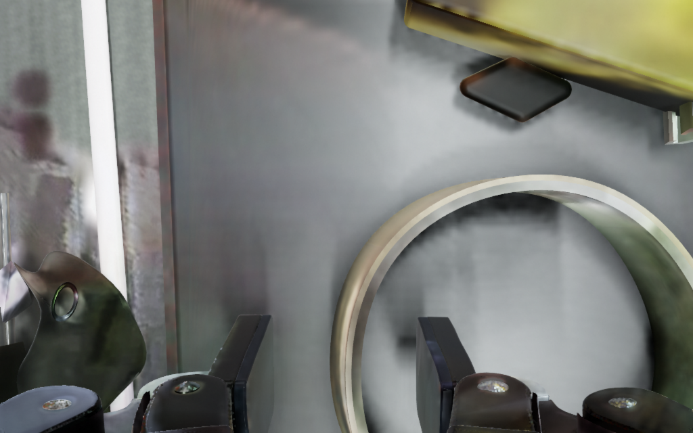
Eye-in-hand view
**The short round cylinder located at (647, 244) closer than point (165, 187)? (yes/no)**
Yes

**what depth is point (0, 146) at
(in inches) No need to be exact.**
40 in

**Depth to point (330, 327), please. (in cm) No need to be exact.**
18 cm

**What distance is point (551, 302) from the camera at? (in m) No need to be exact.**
0.18 m

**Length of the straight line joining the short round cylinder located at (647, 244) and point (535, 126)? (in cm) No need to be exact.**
4 cm

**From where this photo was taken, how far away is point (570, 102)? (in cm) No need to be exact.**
18 cm

